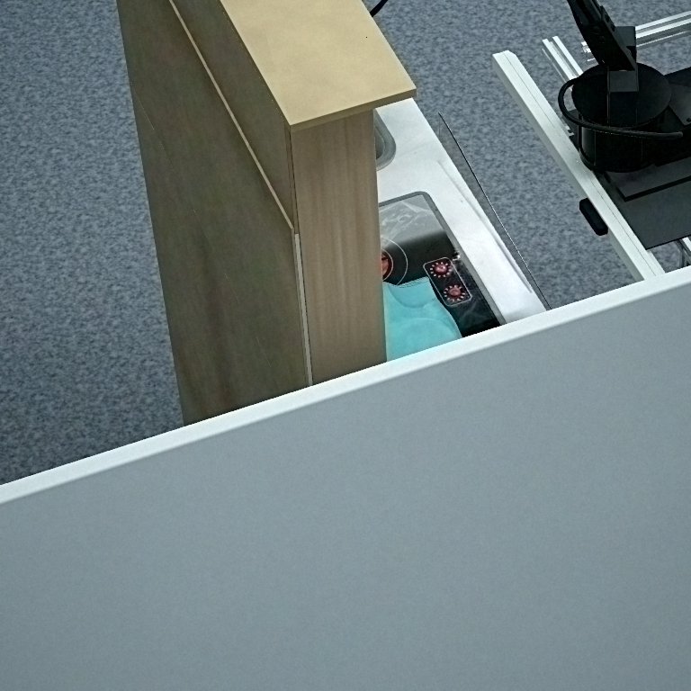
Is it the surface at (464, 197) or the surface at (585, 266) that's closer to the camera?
surface at (464, 197)
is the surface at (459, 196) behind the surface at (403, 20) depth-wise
No.
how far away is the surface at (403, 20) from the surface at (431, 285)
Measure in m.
1.4
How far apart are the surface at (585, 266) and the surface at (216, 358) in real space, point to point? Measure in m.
0.8
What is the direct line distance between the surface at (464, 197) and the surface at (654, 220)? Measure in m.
0.2
